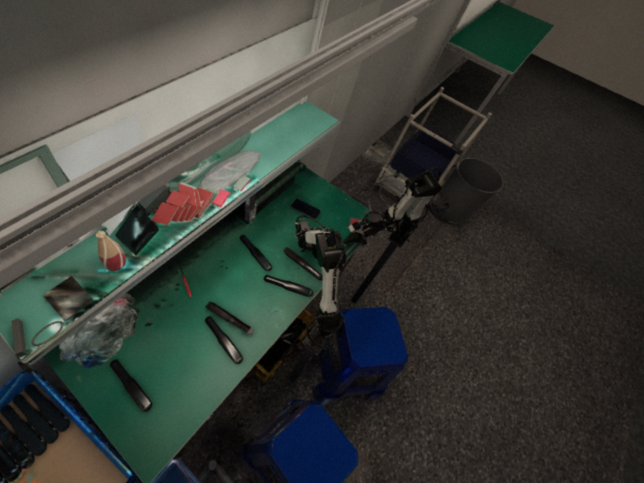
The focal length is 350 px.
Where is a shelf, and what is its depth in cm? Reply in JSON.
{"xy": [26, 295], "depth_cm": 101.8}
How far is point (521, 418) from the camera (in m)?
2.248
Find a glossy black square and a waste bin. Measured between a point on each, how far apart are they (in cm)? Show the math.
Glossy black square: at (139, 235), depth ≈ 114.8 cm
Waste bin: at (459, 205), depth ≈ 292.5 cm
Offset across the image ≈ 198.8 cm
Depth offset = 292.5 − 114.8 = 177.7 cm
Total distance = √(offset across the image² + depth offset²) = √(198.8² + 177.7²) = 266.6 cm
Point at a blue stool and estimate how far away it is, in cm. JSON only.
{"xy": [381, 346], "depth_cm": 177.4}
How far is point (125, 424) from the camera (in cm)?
119.9
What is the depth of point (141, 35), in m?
0.901
